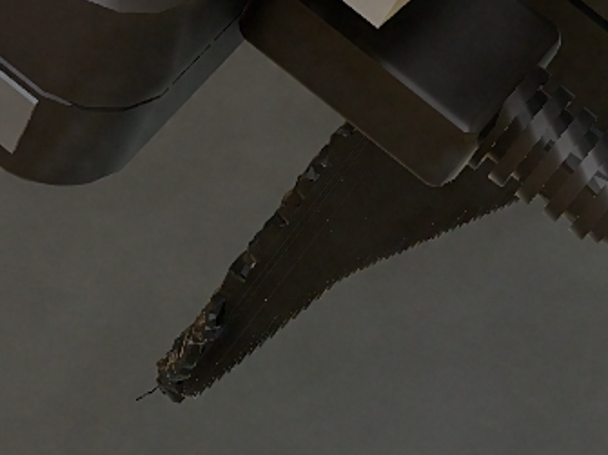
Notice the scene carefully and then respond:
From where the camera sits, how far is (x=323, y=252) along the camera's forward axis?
0.881 feet

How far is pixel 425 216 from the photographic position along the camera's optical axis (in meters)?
0.258

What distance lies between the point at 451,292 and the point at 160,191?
5.9cm

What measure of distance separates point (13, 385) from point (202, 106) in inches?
2.80

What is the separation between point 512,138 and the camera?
194 millimetres

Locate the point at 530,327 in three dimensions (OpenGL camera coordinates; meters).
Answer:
(0.041, -0.018, -0.516)

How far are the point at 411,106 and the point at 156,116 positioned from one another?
1.8 cm

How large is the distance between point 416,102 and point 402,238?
0.071 meters

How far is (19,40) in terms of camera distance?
7.28 inches

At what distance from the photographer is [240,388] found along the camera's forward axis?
508 mm

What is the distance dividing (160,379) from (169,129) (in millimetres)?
249

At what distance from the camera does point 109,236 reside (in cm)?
52.7

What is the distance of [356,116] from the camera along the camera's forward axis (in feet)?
0.638

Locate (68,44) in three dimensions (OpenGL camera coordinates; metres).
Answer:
(-0.015, 0.012, -0.183)

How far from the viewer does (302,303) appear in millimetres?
275

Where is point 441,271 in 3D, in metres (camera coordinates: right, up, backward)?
(0.025, -0.008, -0.523)

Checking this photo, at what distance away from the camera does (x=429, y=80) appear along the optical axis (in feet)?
0.625
